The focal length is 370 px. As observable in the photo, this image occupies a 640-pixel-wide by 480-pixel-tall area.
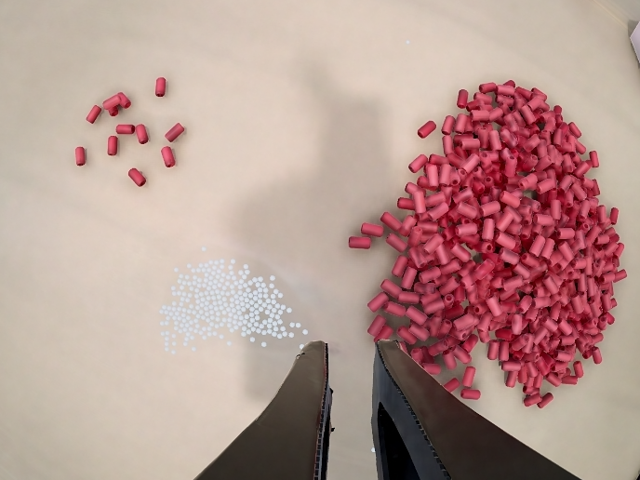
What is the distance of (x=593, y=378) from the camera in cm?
18.3

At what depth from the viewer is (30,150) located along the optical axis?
179 mm

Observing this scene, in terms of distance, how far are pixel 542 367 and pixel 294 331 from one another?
13.7 cm

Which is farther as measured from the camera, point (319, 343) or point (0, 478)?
point (0, 478)

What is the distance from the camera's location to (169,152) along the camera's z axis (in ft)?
0.58

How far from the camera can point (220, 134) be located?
7.22 inches

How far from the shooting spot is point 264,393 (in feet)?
0.58

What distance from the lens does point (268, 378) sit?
0.18 meters

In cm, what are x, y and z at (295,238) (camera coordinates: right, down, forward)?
(-1.2, -0.1, 18.2)

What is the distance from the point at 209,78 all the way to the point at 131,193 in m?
0.08

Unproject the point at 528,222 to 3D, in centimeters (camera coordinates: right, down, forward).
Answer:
(10.7, -0.9, 16.9)

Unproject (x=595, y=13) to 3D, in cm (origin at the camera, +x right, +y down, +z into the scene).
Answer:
(22.4, -18.5, 20.0)

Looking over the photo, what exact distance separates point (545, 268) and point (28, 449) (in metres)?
0.34

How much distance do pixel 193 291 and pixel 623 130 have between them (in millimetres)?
301

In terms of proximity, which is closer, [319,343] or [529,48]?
[319,343]

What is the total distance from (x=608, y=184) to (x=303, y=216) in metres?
0.20

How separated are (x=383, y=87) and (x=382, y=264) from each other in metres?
0.10

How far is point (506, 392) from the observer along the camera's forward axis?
0.592ft

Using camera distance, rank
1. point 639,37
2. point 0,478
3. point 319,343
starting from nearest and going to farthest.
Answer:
point 319,343
point 0,478
point 639,37

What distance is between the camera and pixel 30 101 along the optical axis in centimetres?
18.1

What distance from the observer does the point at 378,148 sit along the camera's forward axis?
186mm

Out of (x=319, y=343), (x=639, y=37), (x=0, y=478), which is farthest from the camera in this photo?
(x=639, y=37)
